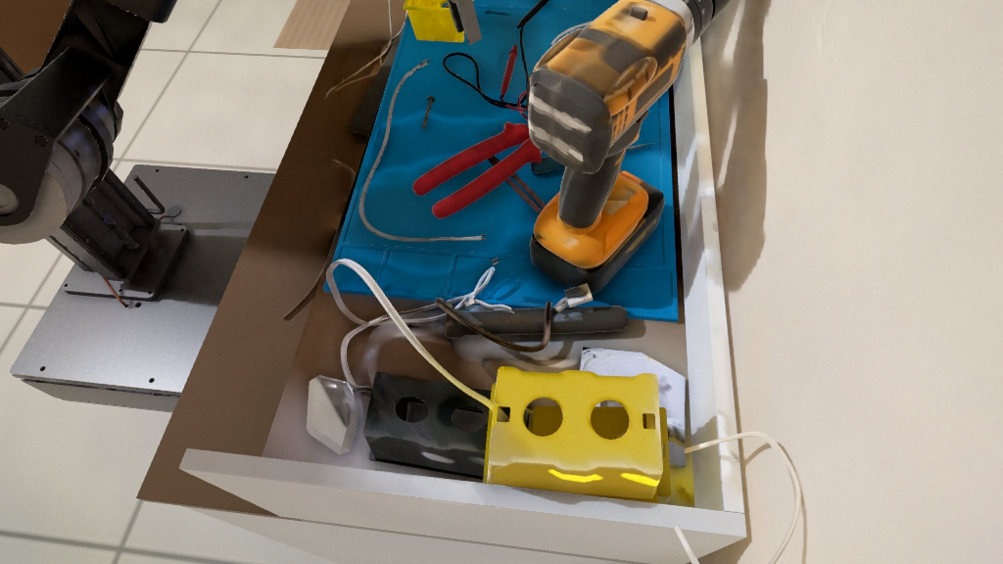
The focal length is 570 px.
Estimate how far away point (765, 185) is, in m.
0.358
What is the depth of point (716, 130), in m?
0.487
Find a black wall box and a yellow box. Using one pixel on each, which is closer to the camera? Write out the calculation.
Black wall box: at (433, 442), depth ≈ 37.8 cm
Yellow box: at (570, 448), depth ≈ 32.6 cm
Compare the depths: 32.6 < 37.8
Closer: yellow box
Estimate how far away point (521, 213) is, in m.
0.538
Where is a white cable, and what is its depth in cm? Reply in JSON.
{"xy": [330, 271], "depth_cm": 41.7}
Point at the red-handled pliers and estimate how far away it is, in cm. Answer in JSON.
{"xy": [465, 160], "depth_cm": 55.2}
